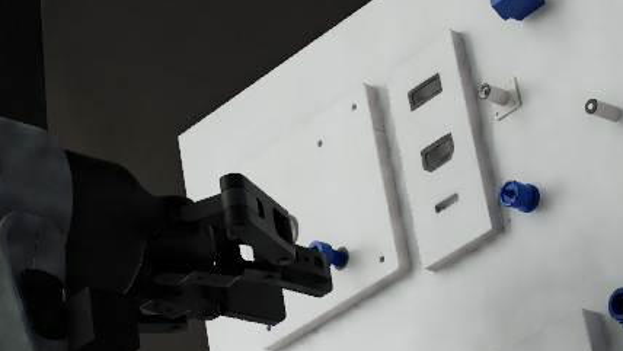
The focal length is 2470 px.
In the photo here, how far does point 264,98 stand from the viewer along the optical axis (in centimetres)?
138.6

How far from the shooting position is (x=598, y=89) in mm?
1196

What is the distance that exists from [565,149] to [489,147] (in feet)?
0.17

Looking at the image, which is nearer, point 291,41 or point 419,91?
point 419,91

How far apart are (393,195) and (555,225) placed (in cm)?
11.6

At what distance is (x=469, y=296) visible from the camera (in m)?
1.23

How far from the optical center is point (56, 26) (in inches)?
61.69

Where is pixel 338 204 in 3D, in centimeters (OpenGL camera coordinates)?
(1.4, -1.5, -130.9)

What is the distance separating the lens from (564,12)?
122.5cm

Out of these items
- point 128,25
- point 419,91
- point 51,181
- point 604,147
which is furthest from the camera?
point 128,25

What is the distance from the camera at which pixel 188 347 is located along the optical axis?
1.40 metres

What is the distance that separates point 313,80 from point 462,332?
19.5 cm

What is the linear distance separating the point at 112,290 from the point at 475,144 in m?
0.22

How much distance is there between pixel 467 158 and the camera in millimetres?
1243

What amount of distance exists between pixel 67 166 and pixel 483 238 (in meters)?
0.24

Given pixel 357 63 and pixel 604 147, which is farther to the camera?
pixel 357 63

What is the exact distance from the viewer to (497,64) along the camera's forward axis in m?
1.25

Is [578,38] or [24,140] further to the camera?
[578,38]

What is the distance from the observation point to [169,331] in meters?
1.22

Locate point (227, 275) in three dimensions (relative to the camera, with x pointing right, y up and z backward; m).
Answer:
(-0.039, -0.047, -1.165)

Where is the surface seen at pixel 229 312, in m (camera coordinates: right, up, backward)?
(-0.040, -0.067, -1.216)

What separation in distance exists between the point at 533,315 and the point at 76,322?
0.24 meters

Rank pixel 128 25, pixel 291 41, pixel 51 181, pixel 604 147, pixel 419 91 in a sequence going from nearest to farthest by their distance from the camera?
pixel 51 181 → pixel 604 147 → pixel 419 91 → pixel 291 41 → pixel 128 25
